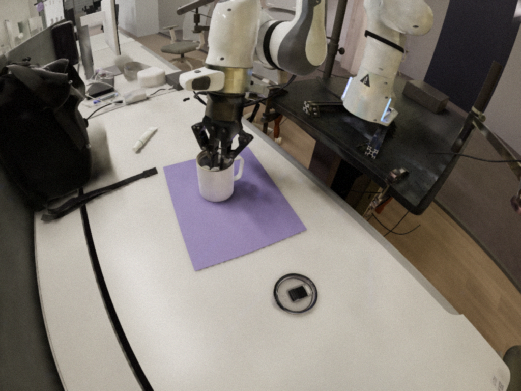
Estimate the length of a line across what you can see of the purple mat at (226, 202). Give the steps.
Actual span ≈ 26.0 cm
Edge pixels: (177, 219), (277, 186)
Span in the image = √((277 - 177)² + (219 - 186)²) = 105 px
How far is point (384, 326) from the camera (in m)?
0.396
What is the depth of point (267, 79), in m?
1.777
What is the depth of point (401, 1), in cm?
37.1
